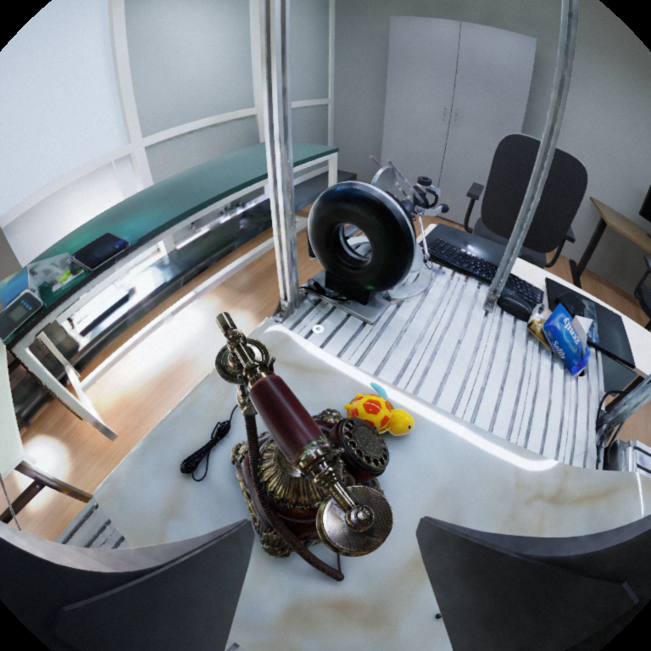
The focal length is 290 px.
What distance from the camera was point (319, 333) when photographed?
1.951 ft

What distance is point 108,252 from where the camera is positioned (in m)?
0.82

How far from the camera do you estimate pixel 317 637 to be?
9.02 inches

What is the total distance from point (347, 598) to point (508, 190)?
1522mm

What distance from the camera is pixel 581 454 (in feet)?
1.25

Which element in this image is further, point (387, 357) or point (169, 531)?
point (387, 357)

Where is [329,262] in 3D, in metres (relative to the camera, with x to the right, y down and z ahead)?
(0.008, -0.138, 0.630)

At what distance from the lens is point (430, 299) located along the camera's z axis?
671 millimetres

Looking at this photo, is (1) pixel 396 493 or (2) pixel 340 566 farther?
(1) pixel 396 493

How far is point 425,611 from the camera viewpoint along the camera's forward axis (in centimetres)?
24.9

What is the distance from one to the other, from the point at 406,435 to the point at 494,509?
201 millimetres

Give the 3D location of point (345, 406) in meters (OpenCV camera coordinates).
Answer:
(0.031, 0.128, 0.450)

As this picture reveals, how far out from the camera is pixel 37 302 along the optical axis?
64.5 cm

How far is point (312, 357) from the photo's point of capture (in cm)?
55.5

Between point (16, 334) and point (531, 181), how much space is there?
1444 mm

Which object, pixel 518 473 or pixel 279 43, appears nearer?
pixel 279 43

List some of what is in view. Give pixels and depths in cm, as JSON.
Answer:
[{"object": "packet", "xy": [533, 327], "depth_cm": 56.8}, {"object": "toy turtle", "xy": [381, 417], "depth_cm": 41.9}, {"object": "bundled black cable", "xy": [191, 463], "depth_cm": 38.9}, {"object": "keyboard", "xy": [462, 261], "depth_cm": 75.9}]

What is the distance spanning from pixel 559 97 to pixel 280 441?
0.68 m
